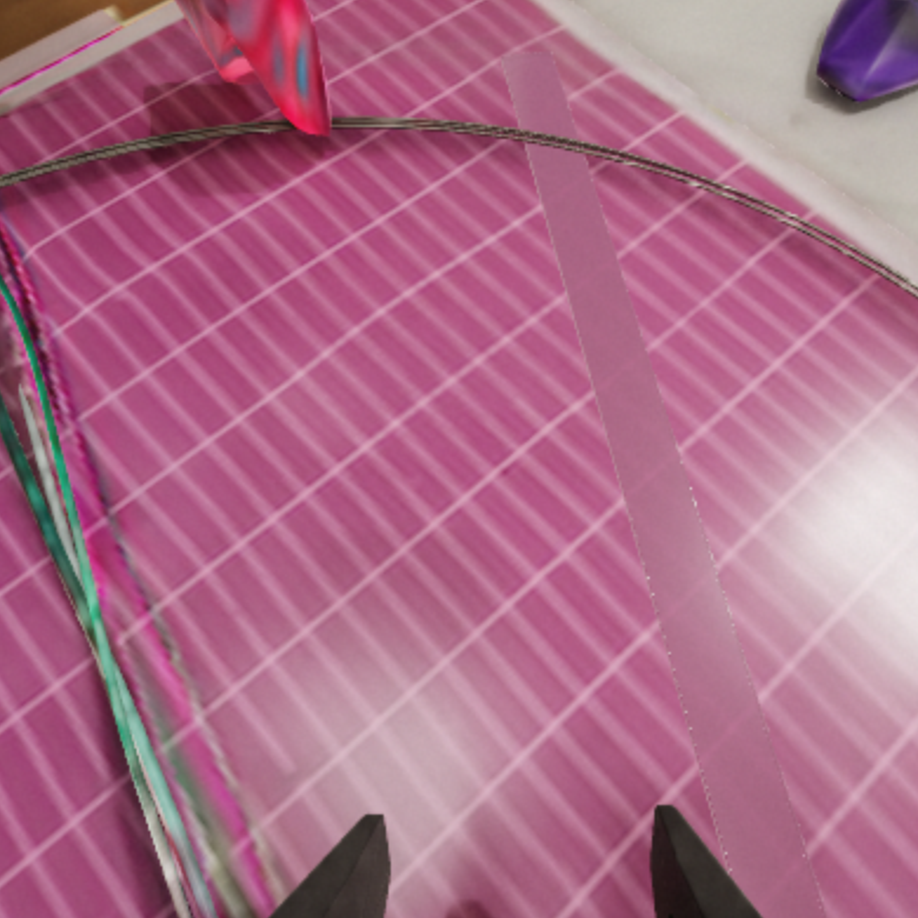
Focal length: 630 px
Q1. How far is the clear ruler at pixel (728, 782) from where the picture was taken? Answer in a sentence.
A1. I'd estimate 14.7 cm.

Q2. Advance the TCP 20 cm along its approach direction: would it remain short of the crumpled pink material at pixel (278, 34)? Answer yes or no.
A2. no

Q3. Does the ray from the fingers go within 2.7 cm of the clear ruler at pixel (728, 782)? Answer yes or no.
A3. no

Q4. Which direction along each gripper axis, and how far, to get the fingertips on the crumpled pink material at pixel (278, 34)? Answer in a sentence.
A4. Go 7.2 cm to the left, 14.6 cm up and 14.7 cm forward.

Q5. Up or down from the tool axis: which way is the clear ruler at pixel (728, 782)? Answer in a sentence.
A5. It's down in the gripper's frame.

